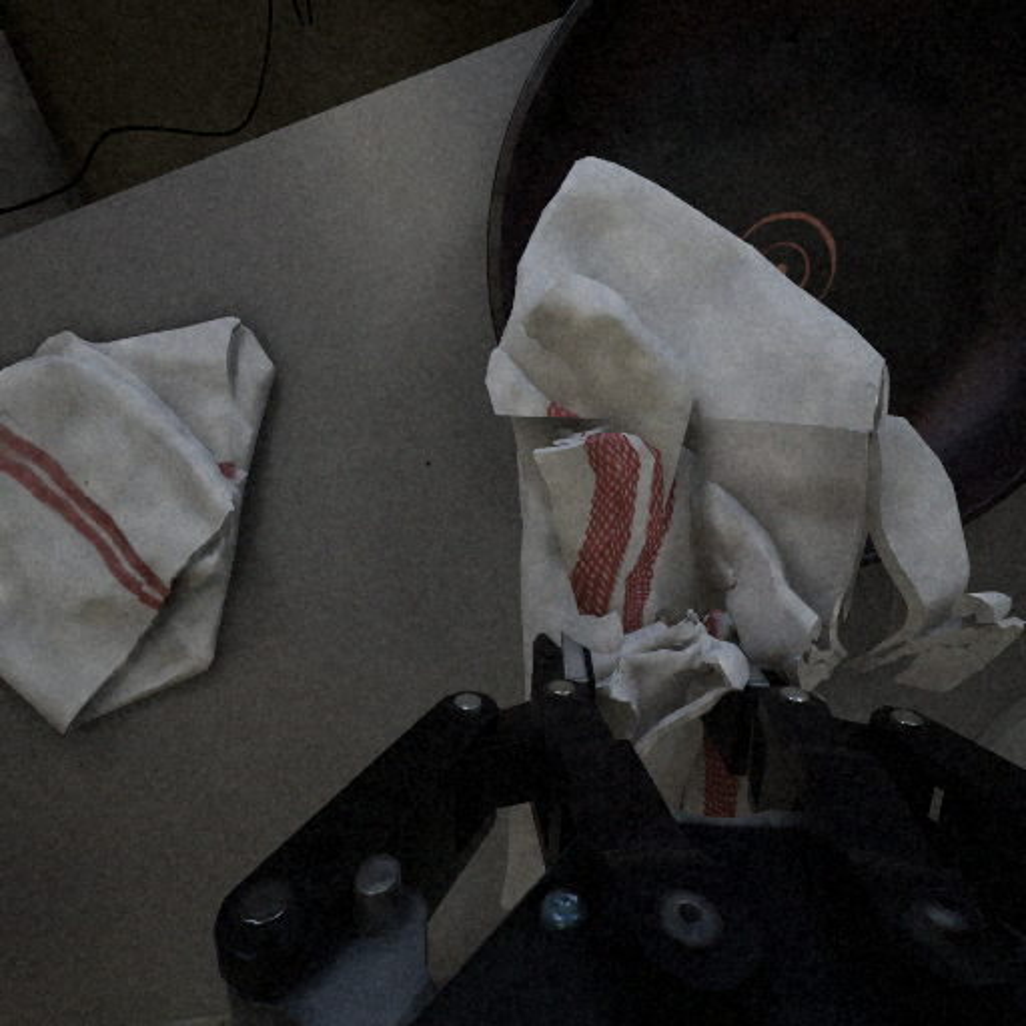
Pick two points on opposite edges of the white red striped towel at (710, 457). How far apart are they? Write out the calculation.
True size ≈ 10.0 cm
Edge pixels: (521, 576), (878, 352)
Apparent size = √((878 − 521)² + (576 − 352)²) = 421 px
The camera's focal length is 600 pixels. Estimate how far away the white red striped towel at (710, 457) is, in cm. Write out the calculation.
Distance = focal length × true size / apparent size = 600 × 10.0 / 421 = 14.3 cm
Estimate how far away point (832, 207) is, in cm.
32.0
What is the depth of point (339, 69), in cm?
111.3
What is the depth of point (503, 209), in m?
0.28
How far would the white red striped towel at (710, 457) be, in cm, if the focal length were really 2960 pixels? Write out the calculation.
Distance = focal length × true size / apparent size = 2960 × 10.0 / 421 = 70.3 cm
